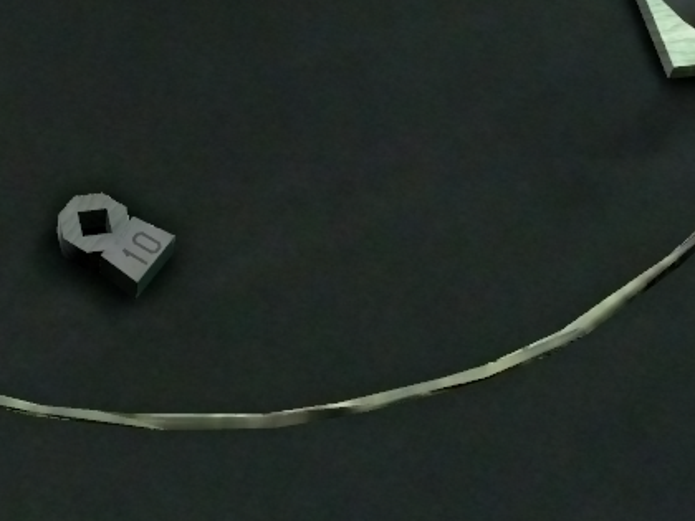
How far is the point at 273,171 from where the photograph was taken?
748 mm

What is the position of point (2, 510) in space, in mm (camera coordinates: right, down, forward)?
(-121, 87, 650)

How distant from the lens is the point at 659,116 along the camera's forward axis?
793mm

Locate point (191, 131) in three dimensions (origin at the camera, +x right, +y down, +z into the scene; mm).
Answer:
(-62, -51, 753)

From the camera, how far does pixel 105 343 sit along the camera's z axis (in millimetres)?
693

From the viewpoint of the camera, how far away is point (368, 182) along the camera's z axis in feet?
2.47

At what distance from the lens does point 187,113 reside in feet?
2.48

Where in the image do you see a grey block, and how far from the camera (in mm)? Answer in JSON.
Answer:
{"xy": [141, 250], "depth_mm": 703}

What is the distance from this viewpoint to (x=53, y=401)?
0.68 meters

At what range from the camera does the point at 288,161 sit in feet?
2.47

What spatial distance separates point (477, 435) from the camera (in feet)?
2.28
